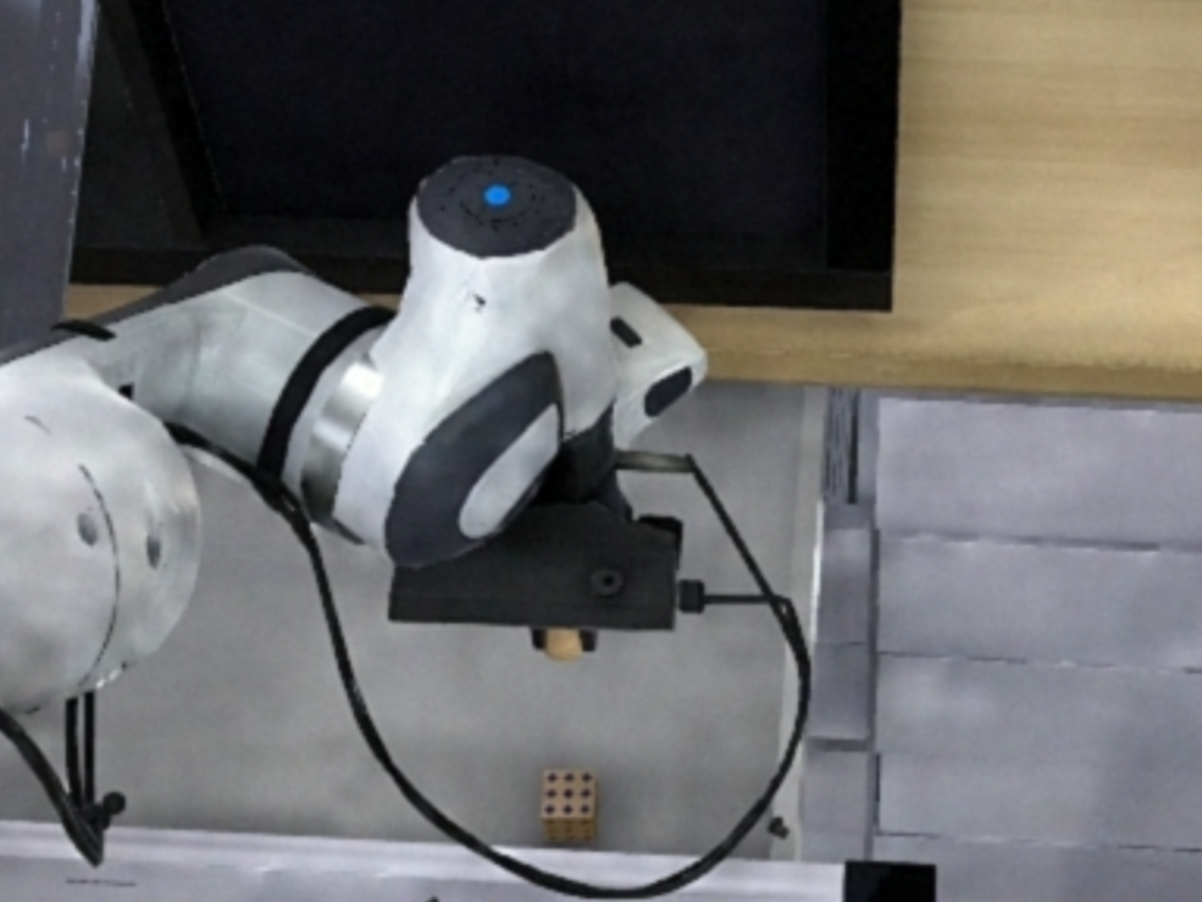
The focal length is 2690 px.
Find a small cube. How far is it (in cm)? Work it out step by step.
Pixel: (558, 809)
Edges: (569, 770), (569, 838)
Apparent size = 838 - 770 = 68 px
Actual size ~ 3.7 cm
Depth = focal length * actual size / apparent size = 2690 * 3.7 / 68 = 146.4 cm
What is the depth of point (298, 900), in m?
1.371
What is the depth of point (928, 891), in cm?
85.7
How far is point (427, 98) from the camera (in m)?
1.391
